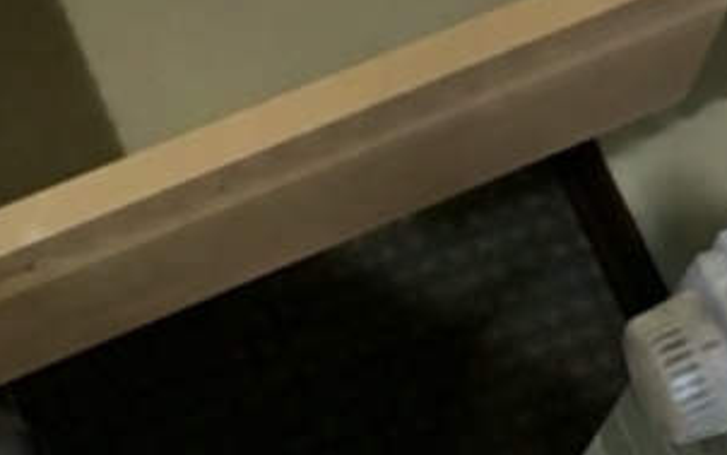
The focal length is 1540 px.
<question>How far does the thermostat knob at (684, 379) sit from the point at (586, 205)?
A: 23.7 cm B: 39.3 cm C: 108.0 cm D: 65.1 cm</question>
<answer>D</answer>
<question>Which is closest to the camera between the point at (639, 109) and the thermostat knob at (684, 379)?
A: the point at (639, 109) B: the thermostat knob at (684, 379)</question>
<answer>B</answer>
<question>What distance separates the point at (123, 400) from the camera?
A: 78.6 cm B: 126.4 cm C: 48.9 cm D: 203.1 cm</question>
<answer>B</answer>
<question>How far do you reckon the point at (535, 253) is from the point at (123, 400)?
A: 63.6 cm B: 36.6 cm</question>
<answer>B</answer>
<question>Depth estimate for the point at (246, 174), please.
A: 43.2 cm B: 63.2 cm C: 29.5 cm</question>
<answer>B</answer>
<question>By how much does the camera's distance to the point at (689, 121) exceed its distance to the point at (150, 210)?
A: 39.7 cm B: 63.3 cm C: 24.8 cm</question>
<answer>A</answer>
